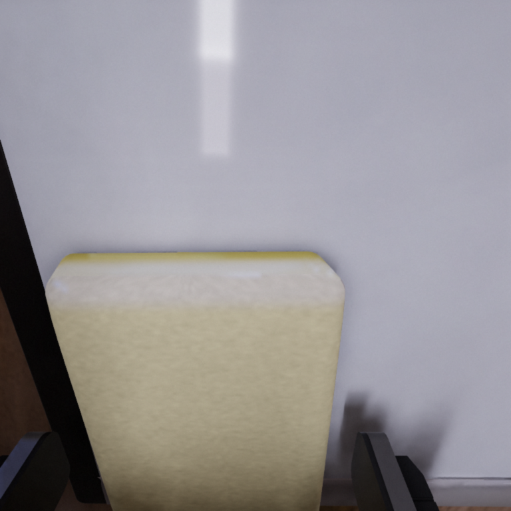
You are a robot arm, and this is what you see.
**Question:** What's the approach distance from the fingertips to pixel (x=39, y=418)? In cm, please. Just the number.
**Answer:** 2.5

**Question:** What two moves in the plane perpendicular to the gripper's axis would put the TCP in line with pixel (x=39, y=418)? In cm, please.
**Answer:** left by 7.5, down by 2.5

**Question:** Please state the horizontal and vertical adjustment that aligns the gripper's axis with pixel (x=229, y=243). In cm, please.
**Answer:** right by 0.6, up by 5.8

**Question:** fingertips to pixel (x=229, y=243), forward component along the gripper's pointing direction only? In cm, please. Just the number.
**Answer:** 1.3

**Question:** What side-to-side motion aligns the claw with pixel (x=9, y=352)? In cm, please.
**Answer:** left by 7.6

